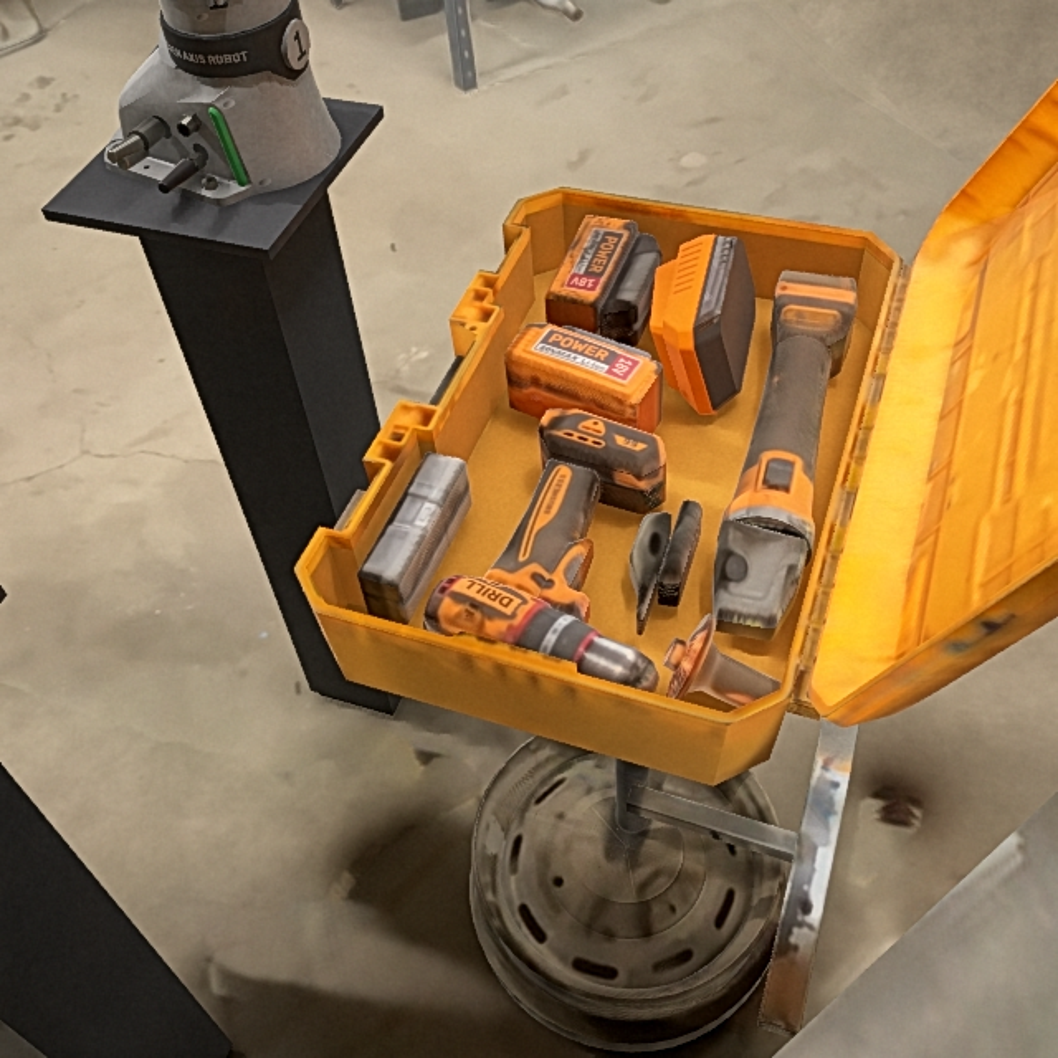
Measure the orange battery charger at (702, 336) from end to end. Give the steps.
Physical size: about 15.2 cm
Edge pixels: (702, 236), (702, 414)
Size in pixels = 414 - 236 = 178 px
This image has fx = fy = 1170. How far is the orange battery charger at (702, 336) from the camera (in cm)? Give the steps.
Depth = focal length * physical size / size in pixels = 1170 * 15.2 / 178 = 99.9 cm
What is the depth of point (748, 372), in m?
0.993
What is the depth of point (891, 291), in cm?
92.8
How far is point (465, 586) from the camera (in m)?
0.790
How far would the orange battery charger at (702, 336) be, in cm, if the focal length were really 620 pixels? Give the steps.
Depth = focal length * physical size / size in pixels = 620 * 15.2 / 178 = 52.9 cm
